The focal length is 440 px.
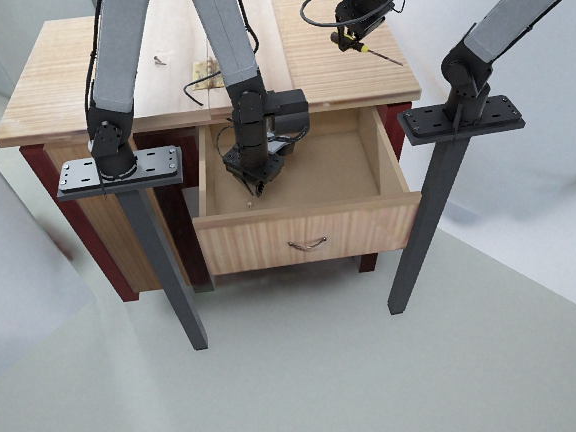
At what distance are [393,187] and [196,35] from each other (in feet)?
1.921

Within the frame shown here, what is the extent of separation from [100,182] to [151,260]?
0.267m

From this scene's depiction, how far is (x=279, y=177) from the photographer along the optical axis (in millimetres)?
1011

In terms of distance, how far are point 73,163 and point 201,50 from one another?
0.404 metres

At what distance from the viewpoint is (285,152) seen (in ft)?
2.769

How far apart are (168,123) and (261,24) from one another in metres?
0.373

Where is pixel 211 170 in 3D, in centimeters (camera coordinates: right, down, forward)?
(-16.8, -10.0, 96.1)

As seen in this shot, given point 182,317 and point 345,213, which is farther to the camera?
point 182,317

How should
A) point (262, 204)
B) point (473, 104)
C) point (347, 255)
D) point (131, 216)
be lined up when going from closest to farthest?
point (473, 104) → point (131, 216) → point (347, 255) → point (262, 204)

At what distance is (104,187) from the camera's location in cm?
73.6

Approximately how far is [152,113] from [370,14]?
0.448 meters

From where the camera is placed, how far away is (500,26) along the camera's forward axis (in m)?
0.646

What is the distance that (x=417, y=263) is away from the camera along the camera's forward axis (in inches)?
45.95

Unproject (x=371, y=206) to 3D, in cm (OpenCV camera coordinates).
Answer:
(14.6, -1.7, 77.3)

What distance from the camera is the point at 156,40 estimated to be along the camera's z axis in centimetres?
102.1

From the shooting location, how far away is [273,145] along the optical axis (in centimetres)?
81.9

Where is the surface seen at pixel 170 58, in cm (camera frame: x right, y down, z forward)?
(-26.2, -35.1, 97.0)

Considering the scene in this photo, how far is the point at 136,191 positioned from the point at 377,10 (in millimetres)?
493

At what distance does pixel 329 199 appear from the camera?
0.964m

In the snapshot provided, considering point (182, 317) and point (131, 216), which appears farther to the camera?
point (182, 317)

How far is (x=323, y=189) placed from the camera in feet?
3.227

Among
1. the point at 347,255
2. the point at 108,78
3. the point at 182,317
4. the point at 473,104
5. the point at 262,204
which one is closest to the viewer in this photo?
the point at 108,78

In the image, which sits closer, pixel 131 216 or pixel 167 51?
pixel 131 216
